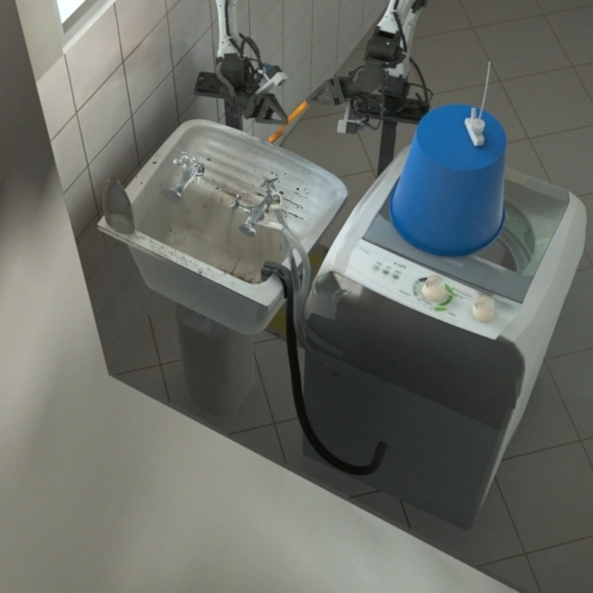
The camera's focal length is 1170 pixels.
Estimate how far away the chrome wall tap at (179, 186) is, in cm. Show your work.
Real size ≈ 11.7 cm
Edge pixels: (169, 201), (198, 163)
Size in pixels = √((198 − 169)² + (201 − 163)²) = 48 px
Distance = focal length × real size / size in pixels = 1170 × 11.7 / 48 = 285.2 cm
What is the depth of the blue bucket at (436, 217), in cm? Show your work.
Real size ≈ 36.8 cm
Edge pixels: (446, 256), (448, 104)
Size in pixels = √((448 − 446)² + (256 − 104)²) = 152 px
Distance = focal length × real size / size in pixels = 1170 × 36.8 / 152 = 283.3 cm
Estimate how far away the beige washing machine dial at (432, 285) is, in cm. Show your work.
Real size ≈ 6.1 cm
Edge pixels: (432, 300), (433, 275)
Size in pixels = √((433 − 432)² + (300 − 275)²) = 25 px
Distance = focal length × real size / size in pixels = 1170 × 6.1 / 25 = 285.5 cm
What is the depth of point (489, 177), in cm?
270.6
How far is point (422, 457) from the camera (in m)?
3.233
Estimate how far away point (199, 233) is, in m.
3.401
